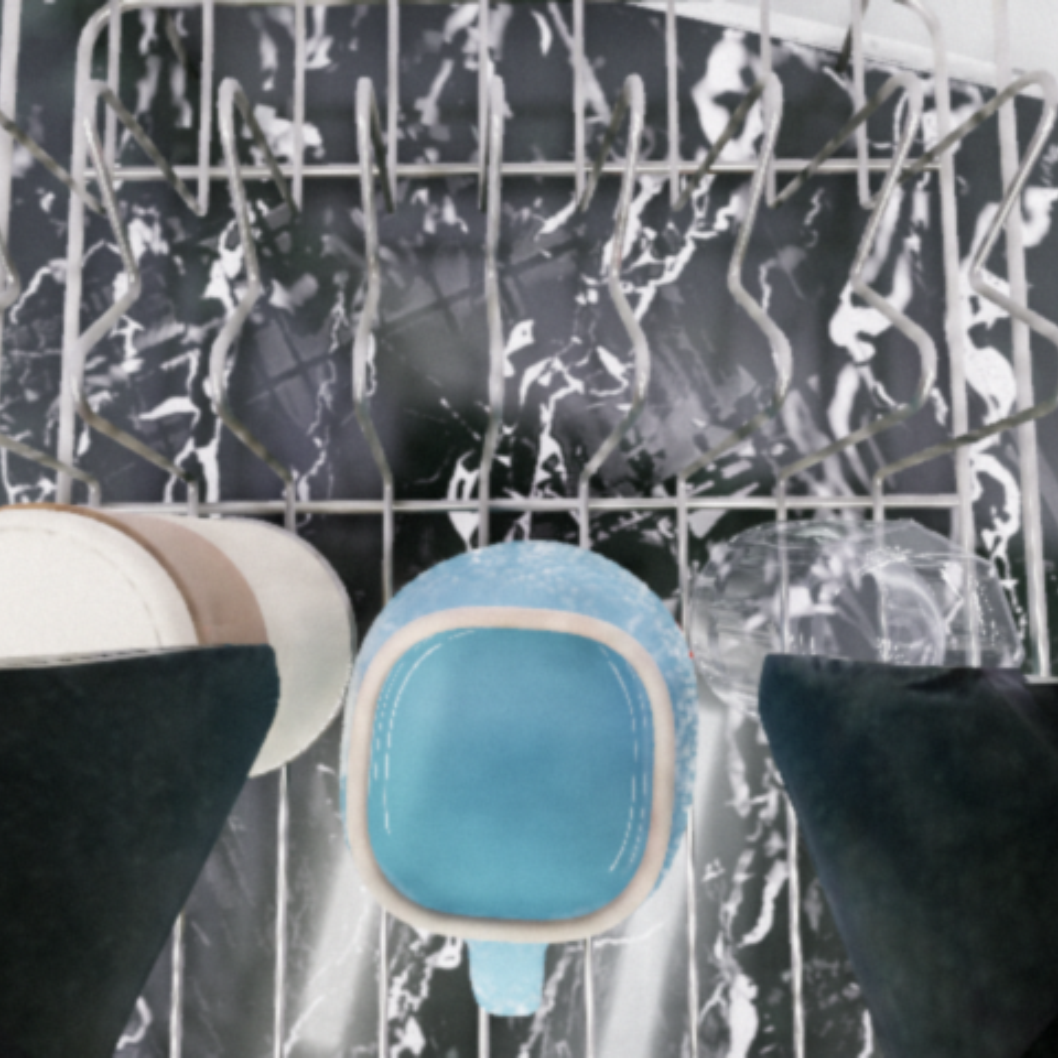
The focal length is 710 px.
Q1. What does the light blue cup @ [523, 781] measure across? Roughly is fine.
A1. 0.07 m.

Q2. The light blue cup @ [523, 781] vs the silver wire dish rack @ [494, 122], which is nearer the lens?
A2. The light blue cup.

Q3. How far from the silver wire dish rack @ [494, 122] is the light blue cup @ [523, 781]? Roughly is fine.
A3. 0.14 m.

